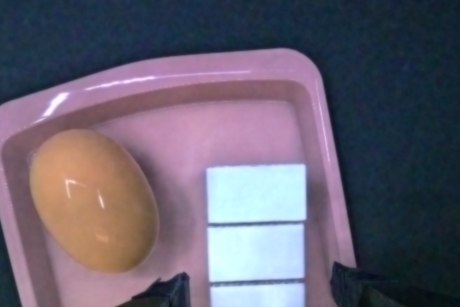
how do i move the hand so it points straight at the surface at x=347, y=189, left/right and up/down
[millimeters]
45 right; 23 up
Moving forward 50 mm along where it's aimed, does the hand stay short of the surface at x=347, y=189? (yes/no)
No
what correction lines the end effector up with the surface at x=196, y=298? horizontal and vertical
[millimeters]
28 left; 25 down
